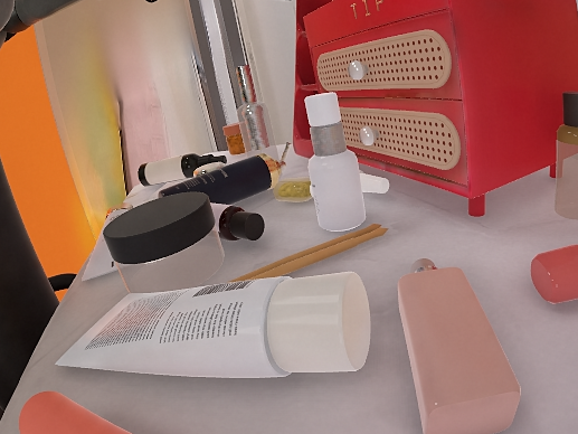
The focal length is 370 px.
Prompt: distance camera the round jar near (172,269)
Give it in inches.
Response: 9

Prompt: I want the one farther from the camera, the small pink bottle near (451,342) or the point at (462,281).
Response: point at (462,281)

Prompt: Does the camera see the point at (356,58) at a greater distance than the large white tube near (216,336)? Write 1 for yes and 0 for no.
Response: 1

Prompt: How far away from the viewer does the point at (509,175) sit? Give it in inches.
Response: 9

Prompt: How far from the small pink bottle near (451,342) is the round jar near (172,269)? Give it in inches.
Response: 7

Prompt: Estimate depth: the point at (574,26). Give it in inches.
Response: 9

Prompt: The point at (253,188) vs the point at (352,364): is the first one nearer the camera? Write 1 for yes and 0 for no.
Response: 0

